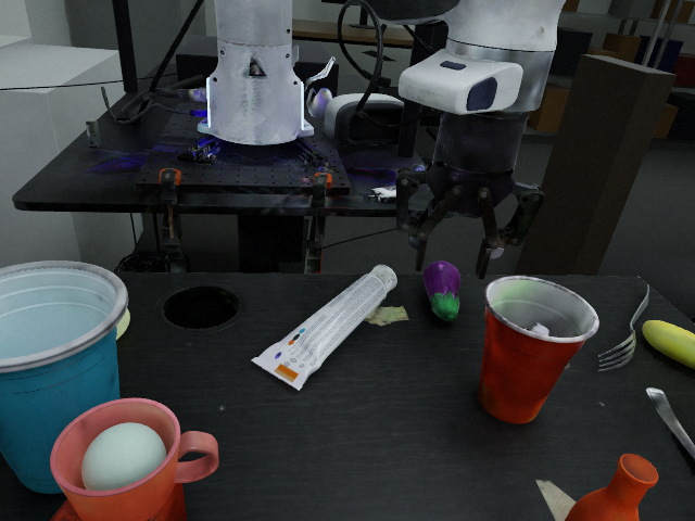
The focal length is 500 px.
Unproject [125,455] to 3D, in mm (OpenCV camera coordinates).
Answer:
(-107, 94, 240)

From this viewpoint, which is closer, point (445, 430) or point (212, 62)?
point (445, 430)

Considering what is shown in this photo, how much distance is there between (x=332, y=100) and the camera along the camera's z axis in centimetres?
90.5

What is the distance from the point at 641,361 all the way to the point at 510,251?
6.211 ft

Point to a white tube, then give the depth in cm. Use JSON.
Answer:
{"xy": [345, 316], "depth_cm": 45.6}

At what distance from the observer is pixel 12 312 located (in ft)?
1.01

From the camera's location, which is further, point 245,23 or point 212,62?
point 212,62

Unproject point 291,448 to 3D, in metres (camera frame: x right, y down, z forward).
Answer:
(-0.040, 0.135, 0.355)

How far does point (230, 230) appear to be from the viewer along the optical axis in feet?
7.31

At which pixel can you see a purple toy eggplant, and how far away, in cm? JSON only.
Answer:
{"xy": [434, 275], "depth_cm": 51.9}

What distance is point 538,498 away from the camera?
339 millimetres

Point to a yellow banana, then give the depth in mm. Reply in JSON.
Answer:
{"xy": [672, 347], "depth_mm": 472}

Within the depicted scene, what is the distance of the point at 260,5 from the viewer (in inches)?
26.62

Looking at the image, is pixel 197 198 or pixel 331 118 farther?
pixel 331 118

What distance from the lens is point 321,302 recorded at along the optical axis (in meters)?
0.52

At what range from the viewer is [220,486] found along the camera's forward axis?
1.066ft

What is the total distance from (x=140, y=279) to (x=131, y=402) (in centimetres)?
27.9

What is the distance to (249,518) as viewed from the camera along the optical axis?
0.31 meters

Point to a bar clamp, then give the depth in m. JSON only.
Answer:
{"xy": [173, 239], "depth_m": 0.662}

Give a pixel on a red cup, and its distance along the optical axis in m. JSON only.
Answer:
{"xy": [526, 355], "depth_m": 0.348}

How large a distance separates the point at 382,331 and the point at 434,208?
129 mm

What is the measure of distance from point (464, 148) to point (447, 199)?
5.7 centimetres
